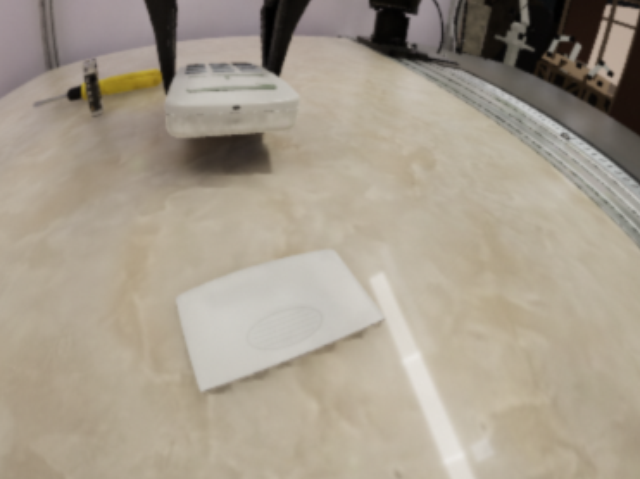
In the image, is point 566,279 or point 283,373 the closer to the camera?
point 283,373

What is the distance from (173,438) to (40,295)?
6.7 cm

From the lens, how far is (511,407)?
0.059 m

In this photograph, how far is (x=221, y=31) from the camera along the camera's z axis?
606 millimetres

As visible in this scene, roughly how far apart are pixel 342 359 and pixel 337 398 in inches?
0.40

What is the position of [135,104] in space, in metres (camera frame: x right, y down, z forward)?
(-0.147, -0.104, 0.205)

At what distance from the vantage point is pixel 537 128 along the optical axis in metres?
0.236

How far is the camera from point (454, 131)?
0.190m

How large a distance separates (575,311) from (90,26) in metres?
0.936

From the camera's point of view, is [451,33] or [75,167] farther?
[451,33]

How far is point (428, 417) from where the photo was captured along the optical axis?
0.059 meters

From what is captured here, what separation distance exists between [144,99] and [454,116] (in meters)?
0.250

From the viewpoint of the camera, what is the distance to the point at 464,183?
0.137 metres

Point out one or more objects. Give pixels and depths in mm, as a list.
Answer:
- yellow screwdriver (121, 85): 225 mm
- white remote control (211, 93): 107 mm
- battery cover (263, 323): 74 mm

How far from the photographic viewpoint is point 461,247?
0.103 metres

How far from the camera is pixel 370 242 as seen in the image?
0.335 feet

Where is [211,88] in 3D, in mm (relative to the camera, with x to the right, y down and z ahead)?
(-44, -60, 112)

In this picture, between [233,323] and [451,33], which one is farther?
[451,33]
